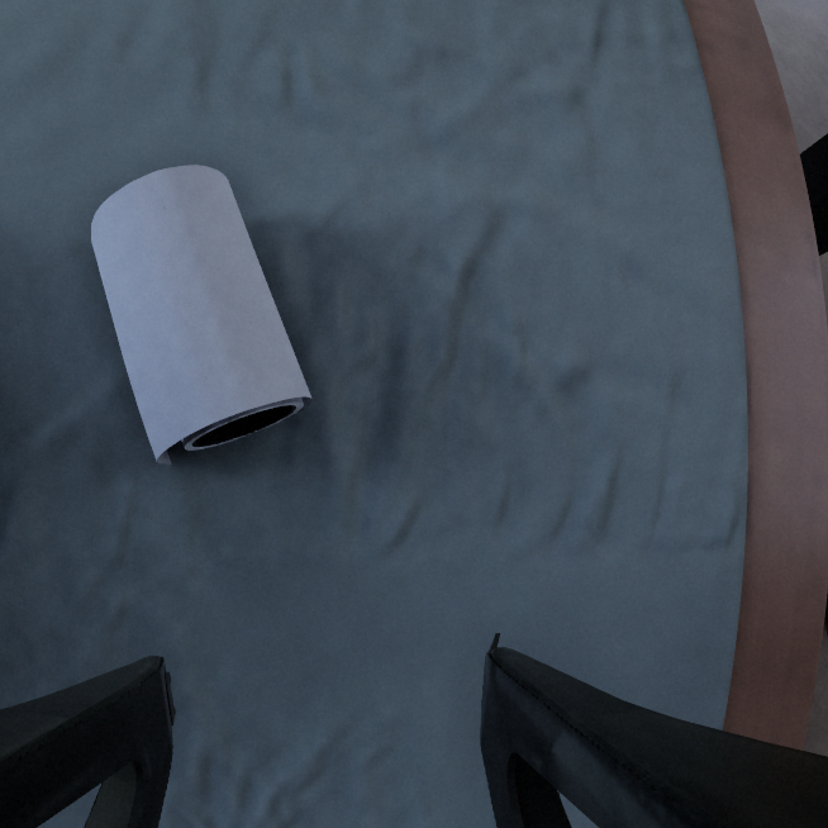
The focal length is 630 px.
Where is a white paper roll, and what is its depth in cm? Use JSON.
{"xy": [188, 376], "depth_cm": 11.7}
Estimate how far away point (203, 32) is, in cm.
16.0
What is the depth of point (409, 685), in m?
0.14
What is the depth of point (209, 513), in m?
0.15
